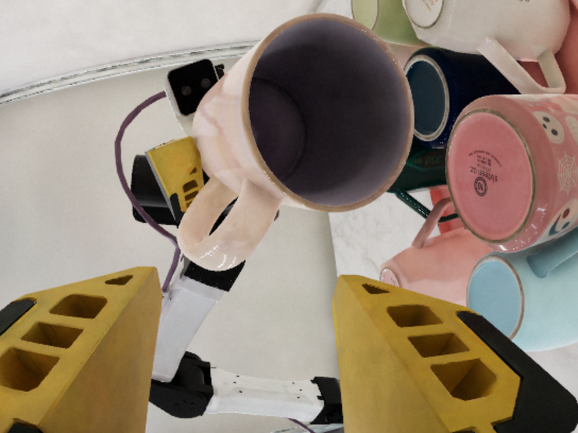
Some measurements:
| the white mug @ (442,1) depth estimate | 18 centimeters |
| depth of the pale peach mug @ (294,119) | 25 centimeters |
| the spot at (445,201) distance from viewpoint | 33 centimeters |
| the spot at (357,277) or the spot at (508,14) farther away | the spot at (508,14) |
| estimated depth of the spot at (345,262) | 80 centimeters |
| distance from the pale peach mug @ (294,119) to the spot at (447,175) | 11 centimeters |
